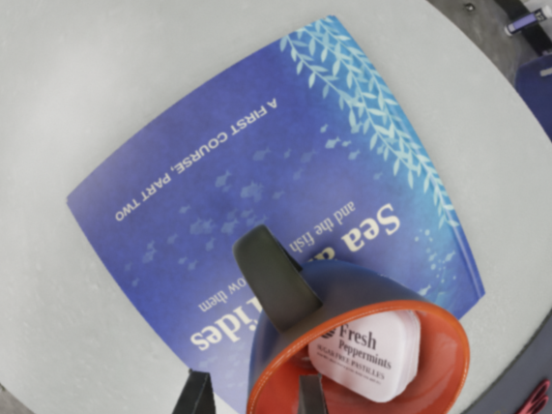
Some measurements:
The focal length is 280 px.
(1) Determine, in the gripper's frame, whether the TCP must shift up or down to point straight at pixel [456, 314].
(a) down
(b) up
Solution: (a) down
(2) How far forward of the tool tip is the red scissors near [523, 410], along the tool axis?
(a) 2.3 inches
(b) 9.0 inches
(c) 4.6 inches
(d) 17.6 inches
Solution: (c) 4.6 inches
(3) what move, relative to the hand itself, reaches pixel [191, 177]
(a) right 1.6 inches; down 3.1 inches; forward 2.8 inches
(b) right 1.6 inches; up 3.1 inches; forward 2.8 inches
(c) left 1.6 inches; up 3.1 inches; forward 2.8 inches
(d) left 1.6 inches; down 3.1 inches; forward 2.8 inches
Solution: (c) left 1.6 inches; up 3.1 inches; forward 2.8 inches
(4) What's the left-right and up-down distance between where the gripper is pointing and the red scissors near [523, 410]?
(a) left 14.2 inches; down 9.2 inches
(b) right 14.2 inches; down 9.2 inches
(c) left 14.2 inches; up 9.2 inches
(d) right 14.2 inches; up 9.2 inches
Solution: (b) right 14.2 inches; down 9.2 inches
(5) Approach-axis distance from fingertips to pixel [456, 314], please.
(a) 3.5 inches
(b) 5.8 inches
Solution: (a) 3.5 inches
